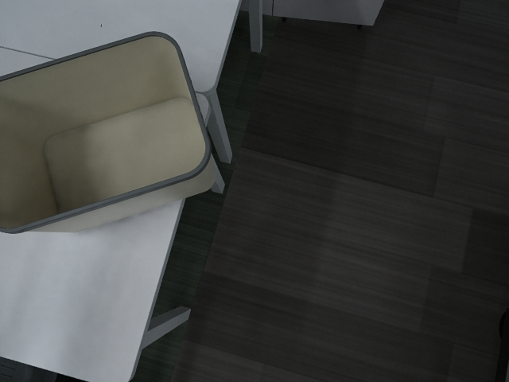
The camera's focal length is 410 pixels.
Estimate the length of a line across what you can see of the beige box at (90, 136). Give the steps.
Real span ≈ 28.5 cm
Edges: (66, 56), (115, 220)
Apparent span = sqrt((115 - 66)^2 + (220 - 56)^2) = 171 px
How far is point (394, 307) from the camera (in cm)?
148.0
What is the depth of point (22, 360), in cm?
76.0
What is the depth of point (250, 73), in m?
1.668
